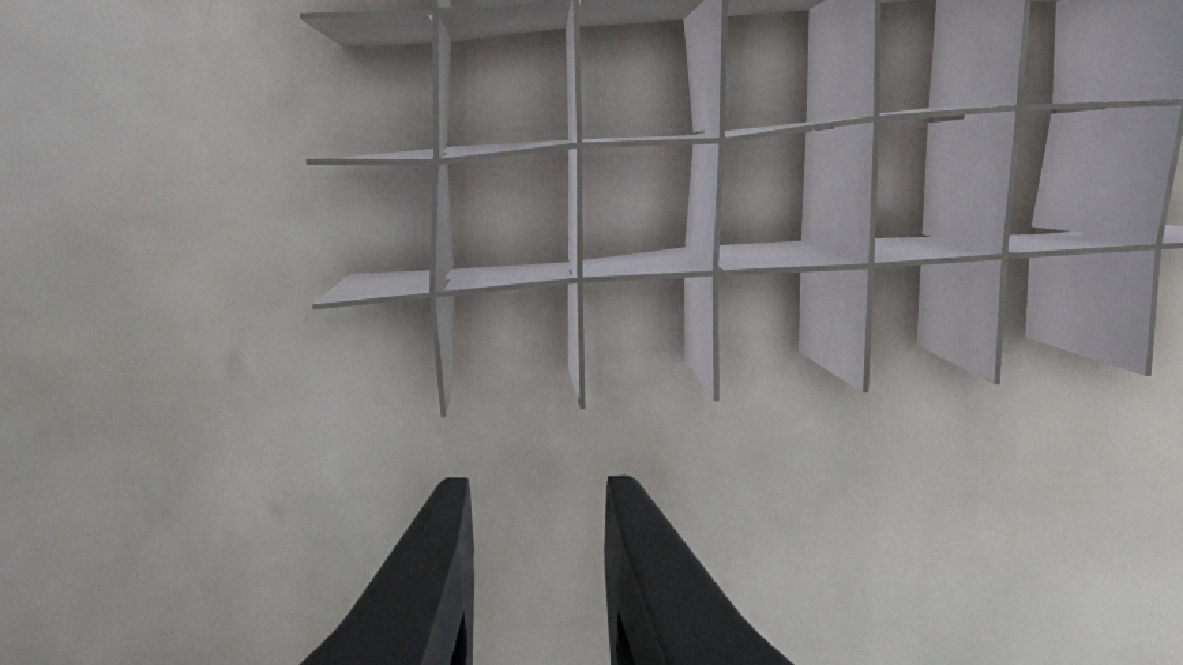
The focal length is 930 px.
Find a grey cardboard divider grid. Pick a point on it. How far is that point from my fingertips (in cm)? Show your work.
Where the fingertips would meet: pixel (538, 516), depth ≈ 11.0 cm
Grey cardboard divider grid: pixel (977, 75), depth ≈ 13.5 cm
Forward = object depth − fingertip depth = 13.5 − 11.0 = 2.5 cm
Right of the fingertips ≈ 6.5 cm
Down from the fingertips ≈ -5.8 cm
Total distance = √(forward² + right² + down²) = √(2.5² + 6.5² + (-5.8)²) = 9.1 cm
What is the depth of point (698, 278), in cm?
14.2
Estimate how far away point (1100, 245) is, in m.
0.128
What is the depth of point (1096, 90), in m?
0.140
